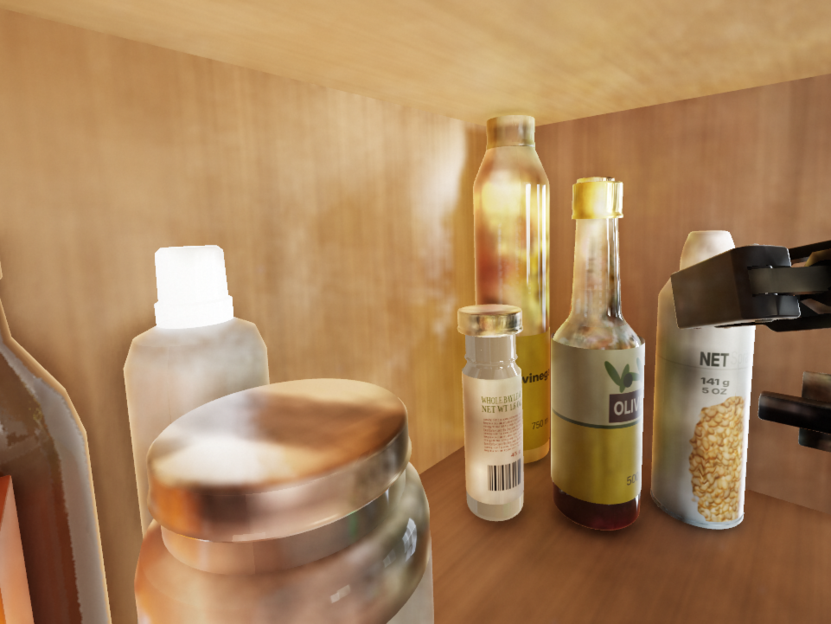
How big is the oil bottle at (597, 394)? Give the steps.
Real size ≈ 19.7 cm
Edges: (597, 218), (597, 529)
Size in pixels = 529 - 218 = 311 px
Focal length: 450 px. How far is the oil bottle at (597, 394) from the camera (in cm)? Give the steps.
Depth = focal length * real size / size in pixels = 450 * 19.7 / 311 = 28.5 cm
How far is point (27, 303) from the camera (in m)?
0.18
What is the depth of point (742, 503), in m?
0.29
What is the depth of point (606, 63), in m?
0.25
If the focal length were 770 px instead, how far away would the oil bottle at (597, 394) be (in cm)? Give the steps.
Depth = focal length * real size / size in pixels = 770 * 19.7 / 311 = 48.8 cm
